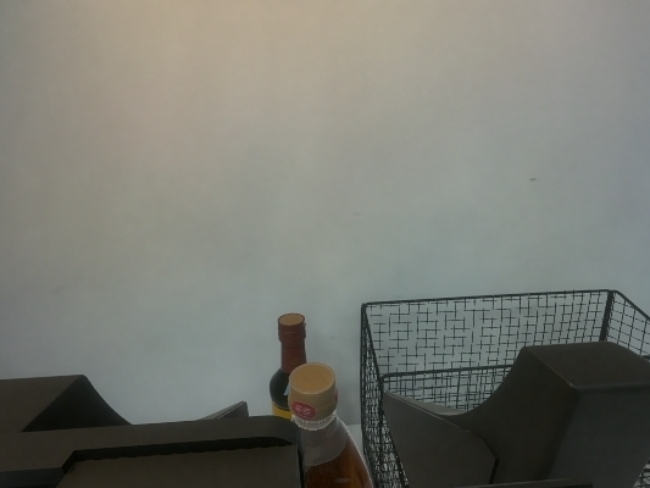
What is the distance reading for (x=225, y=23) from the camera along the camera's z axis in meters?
0.324

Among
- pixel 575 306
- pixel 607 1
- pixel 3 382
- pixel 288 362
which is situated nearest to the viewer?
pixel 3 382

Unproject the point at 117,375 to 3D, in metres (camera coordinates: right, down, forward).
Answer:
(-0.313, 0.198, 0.394)

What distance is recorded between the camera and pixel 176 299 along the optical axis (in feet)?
1.250

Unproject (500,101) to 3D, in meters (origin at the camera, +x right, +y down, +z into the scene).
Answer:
(0.241, -0.196, 0.375)

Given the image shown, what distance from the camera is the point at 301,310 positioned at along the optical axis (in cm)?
40.3

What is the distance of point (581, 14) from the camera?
14.33 inches

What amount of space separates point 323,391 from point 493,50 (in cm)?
45.8

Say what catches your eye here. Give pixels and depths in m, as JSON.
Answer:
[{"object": "black wire rack", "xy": [610, 297], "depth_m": 0.380}]

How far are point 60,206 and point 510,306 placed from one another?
67.0 cm

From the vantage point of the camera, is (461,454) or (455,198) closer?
(461,454)

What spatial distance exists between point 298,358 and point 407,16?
1.450 ft

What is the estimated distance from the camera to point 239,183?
0.360 metres

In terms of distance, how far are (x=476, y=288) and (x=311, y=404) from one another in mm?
354

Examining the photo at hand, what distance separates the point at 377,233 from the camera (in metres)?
0.393

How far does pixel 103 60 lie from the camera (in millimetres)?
318

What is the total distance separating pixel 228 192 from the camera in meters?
0.361
